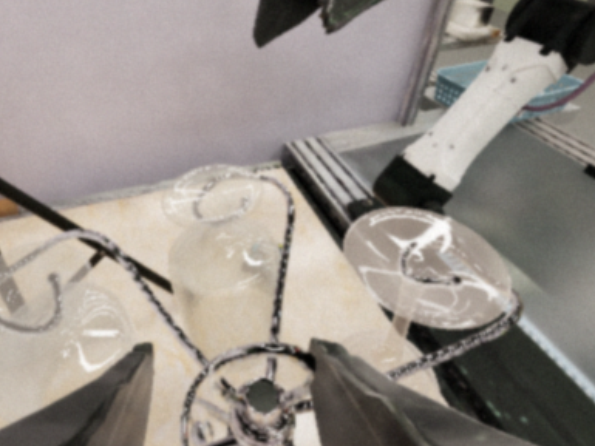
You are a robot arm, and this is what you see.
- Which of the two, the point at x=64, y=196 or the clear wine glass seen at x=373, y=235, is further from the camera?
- the point at x=64, y=196
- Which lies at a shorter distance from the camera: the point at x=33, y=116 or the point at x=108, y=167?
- the point at x=33, y=116
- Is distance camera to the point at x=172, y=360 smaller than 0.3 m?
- no
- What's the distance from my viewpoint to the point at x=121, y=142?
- 0.664 m
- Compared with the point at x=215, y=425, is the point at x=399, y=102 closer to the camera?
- no
